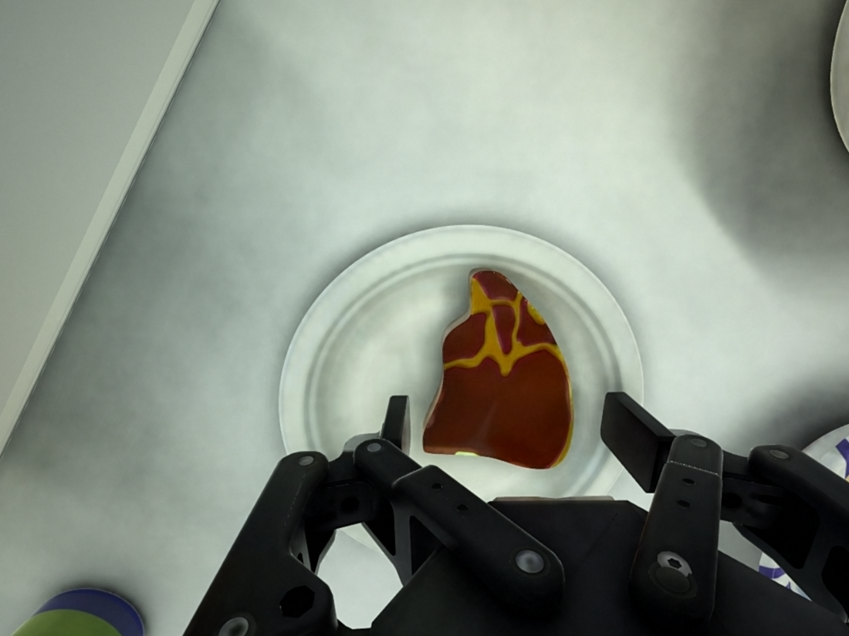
Operator: What's the brown toy food's width in cm?
Robot: 5.3 cm
